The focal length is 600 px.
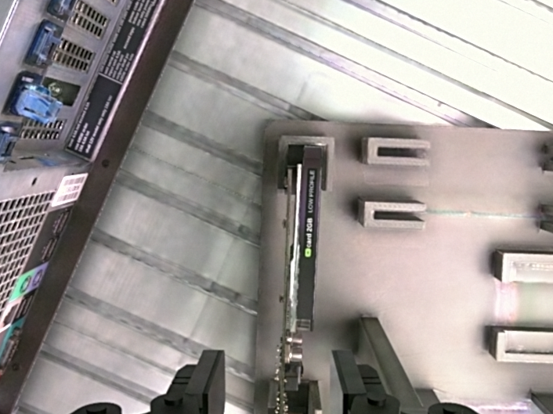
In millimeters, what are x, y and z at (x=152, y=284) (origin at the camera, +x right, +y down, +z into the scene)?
(-77, 48, 378)

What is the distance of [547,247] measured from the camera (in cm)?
36.5

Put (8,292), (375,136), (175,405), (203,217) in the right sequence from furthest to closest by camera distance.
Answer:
(203,217) > (375,136) > (8,292) > (175,405)

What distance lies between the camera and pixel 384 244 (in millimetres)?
366

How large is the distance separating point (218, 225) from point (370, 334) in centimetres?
11.8

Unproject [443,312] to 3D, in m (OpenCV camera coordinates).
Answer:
(0.103, 0.065, 0.370)

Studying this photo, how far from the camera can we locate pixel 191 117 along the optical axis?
36.7cm

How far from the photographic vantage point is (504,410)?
0.376 metres

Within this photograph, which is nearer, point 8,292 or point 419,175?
point 8,292

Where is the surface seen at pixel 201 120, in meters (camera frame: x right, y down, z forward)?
(-0.046, -0.054, 0.367)

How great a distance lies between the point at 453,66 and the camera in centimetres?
36.1

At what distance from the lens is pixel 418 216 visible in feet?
1.194

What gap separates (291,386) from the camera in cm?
29.9

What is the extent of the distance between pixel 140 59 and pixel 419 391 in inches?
10.23

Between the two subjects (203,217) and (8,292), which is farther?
(203,217)

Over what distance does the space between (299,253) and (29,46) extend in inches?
5.82

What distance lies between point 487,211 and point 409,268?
0.059 metres

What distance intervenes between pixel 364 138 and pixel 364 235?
0.059m

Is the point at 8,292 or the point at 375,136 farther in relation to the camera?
the point at 375,136

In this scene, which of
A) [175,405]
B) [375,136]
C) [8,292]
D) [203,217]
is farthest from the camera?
[203,217]

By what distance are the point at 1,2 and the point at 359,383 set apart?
0.532 feet

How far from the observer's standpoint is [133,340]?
38.2 centimetres

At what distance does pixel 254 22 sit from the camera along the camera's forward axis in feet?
1.221
